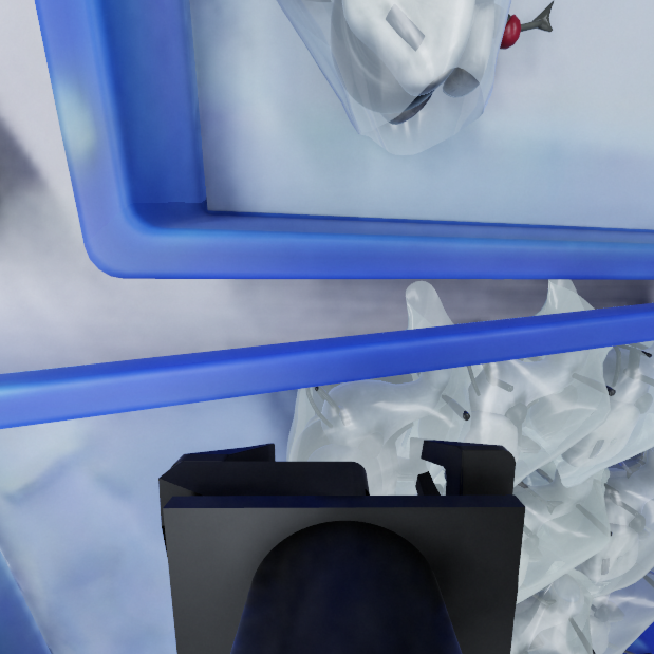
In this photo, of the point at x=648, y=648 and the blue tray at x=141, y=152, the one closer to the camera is the blue tray at x=141, y=152.
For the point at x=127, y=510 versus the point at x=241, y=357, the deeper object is the point at x=127, y=510.
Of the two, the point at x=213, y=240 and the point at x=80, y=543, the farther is the point at x=80, y=543.
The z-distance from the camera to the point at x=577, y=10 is 8.0 in.
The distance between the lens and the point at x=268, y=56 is 7.2 in.
